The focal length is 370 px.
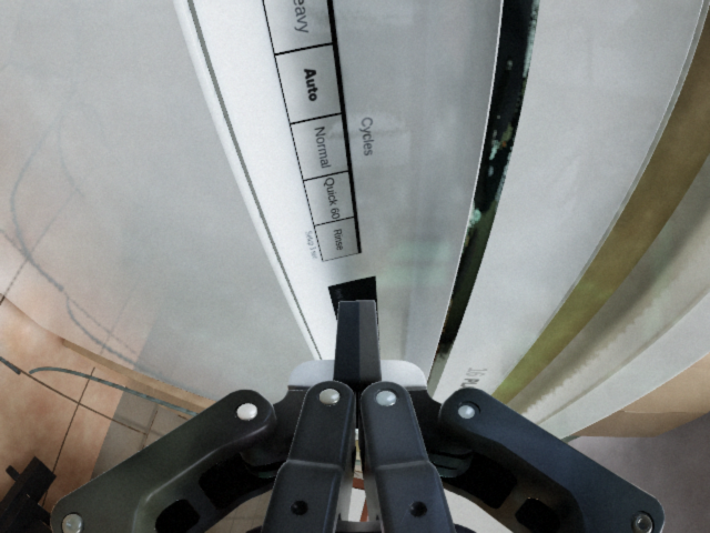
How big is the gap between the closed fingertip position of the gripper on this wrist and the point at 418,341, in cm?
9.5

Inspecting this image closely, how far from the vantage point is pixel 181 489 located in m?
0.060

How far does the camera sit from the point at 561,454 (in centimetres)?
6.2

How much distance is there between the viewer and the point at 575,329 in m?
0.162

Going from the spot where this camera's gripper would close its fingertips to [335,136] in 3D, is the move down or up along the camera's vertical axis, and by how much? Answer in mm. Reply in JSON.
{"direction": "up", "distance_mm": 56}

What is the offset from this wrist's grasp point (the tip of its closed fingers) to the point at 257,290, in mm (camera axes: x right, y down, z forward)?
(-42, -10, 27)

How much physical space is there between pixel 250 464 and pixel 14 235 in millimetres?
267

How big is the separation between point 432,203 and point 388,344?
0.375ft

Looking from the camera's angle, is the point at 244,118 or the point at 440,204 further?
the point at 440,204

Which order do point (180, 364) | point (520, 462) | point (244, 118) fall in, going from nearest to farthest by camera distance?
1. point (520, 462)
2. point (244, 118)
3. point (180, 364)

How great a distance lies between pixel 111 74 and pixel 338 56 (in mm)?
62

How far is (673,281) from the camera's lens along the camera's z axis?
3.47 inches

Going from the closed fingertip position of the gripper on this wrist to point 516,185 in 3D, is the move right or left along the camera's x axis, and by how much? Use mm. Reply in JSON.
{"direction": "right", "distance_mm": 36}

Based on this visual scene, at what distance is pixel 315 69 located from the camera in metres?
0.080

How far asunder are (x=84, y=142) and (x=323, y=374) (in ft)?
0.365

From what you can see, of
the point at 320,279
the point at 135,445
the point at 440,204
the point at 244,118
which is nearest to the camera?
the point at 244,118

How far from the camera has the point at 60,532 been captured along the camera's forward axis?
0.135ft

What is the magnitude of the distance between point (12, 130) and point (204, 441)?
149 millimetres

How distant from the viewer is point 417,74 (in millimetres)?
84

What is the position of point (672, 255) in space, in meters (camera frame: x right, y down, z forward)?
(0.105, -0.004, 0.090)

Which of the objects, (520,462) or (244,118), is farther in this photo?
(244,118)

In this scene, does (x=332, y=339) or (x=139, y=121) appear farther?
(x=332, y=339)

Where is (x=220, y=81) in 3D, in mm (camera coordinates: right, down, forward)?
(-32, -44, 77)

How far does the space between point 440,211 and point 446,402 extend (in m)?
0.069

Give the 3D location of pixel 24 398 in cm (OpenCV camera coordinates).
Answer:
(-78.8, 31.4, 58.7)

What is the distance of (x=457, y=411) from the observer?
2.97 inches

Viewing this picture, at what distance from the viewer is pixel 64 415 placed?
2.328ft
